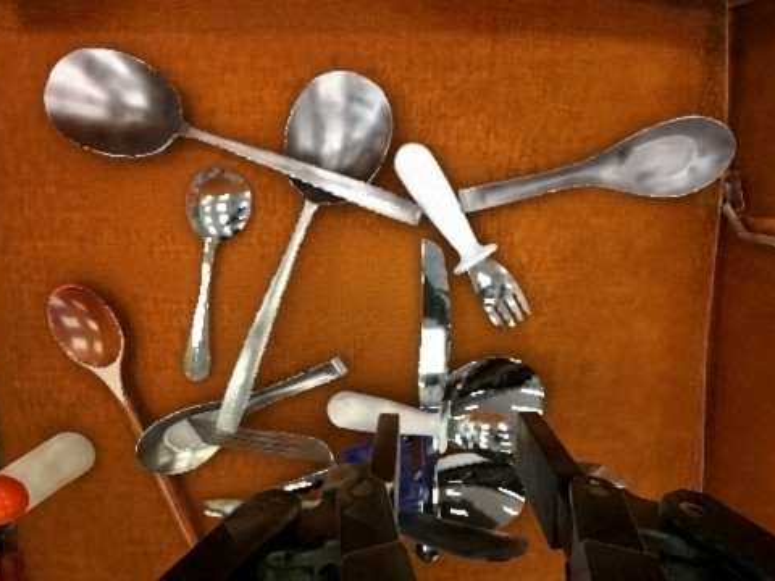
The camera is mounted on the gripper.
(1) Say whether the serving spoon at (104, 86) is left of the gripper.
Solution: yes
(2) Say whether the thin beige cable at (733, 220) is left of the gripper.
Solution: no
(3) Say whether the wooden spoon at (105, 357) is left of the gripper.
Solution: yes
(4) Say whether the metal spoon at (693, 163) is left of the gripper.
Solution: no
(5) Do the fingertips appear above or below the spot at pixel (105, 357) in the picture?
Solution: below
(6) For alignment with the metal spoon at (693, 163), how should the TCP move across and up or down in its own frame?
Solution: right 157 mm, then up 117 mm
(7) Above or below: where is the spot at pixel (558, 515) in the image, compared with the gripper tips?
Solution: below
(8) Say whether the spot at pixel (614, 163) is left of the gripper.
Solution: no
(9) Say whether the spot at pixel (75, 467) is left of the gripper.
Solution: yes
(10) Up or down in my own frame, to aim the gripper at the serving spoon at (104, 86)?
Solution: up
